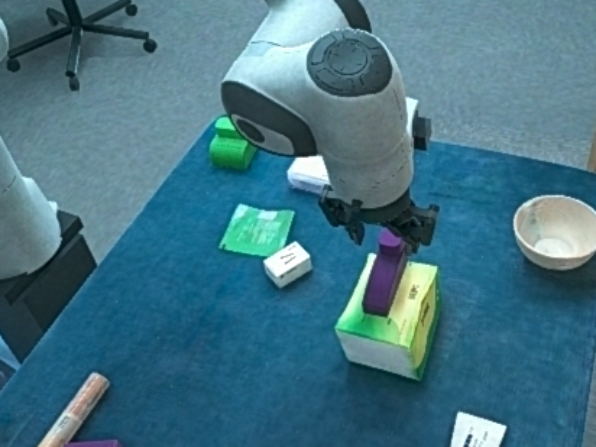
(1) Given the point at [554, 308] and the green packet at [243, 226], return the one farther from the camera.
Solution: the green packet at [243, 226]
(2) distance from camera to the purple block at [382, 284]? No need to be exact.
Solution: ~33 inches
(3) The brown wooden rod at [67, 423] closer than the beige bowl at [557, 220]? True or false?
Solution: true
(4) At what distance from the camera does the point at [343, 20] appear? No need to be exact.
Solution: ~25 inches
